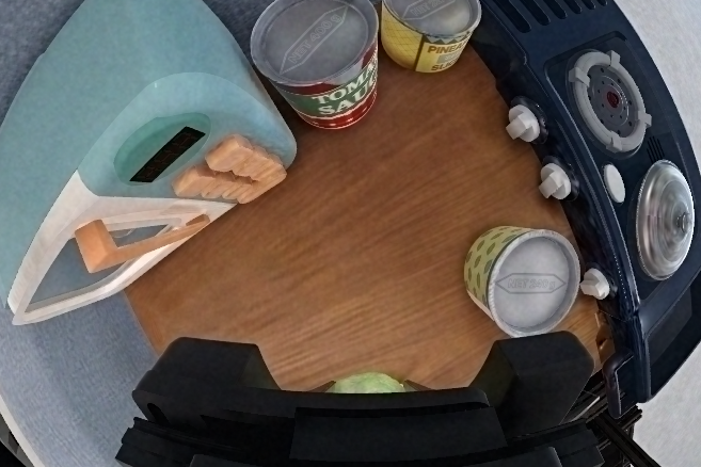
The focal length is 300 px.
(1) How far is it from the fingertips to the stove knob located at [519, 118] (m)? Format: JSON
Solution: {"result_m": 0.192}
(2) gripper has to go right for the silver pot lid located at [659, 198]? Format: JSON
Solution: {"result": true}
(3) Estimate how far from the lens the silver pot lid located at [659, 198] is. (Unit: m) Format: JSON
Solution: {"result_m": 0.134}
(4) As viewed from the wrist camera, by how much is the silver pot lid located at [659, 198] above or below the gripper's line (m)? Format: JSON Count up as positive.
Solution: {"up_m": 0.107}
